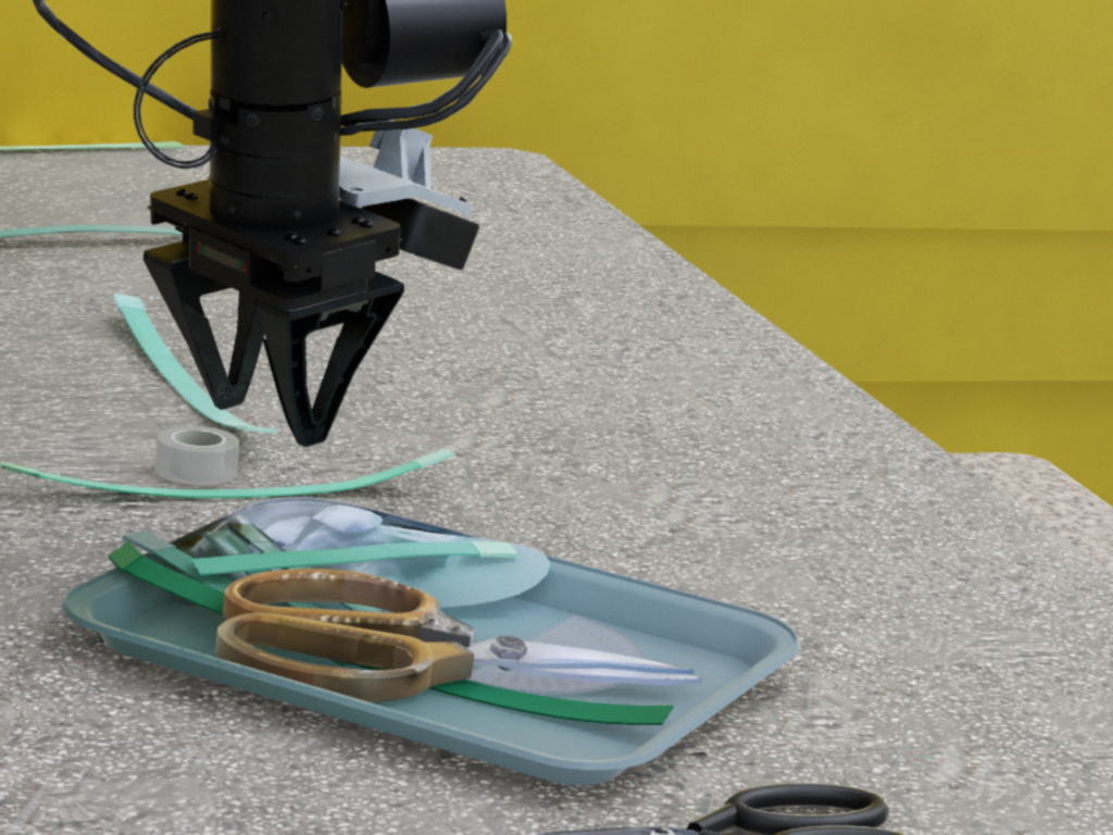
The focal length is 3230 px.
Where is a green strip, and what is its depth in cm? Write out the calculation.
Location: (484, 696)
Endpoints: (429, 688), (666, 718)
Span in the image = sqrt((666 - 429)^2 + (718 - 688)^2) = 239 px
Physical span: about 10.5 cm
Depth = focal length * physical span / span in the image = 3230 * 10.5 / 239 = 141.9 cm
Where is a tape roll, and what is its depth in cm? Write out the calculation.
Location: (187, 463)
Endpoints: (155, 453), (237, 458)
Span in the image = sqrt((237 - 155)^2 + (458 - 453)^2) = 82 px
Physical span: about 4.1 cm
Depth = focal length * physical span / span in the image = 3230 * 4.1 / 82 = 161.5 cm
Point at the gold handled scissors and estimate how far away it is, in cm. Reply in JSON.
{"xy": [419, 660], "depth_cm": 136.3}
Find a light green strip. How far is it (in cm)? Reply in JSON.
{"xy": [188, 385], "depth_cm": 175.9}
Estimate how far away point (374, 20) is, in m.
1.40
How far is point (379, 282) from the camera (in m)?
1.42
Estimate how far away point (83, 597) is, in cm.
139.5
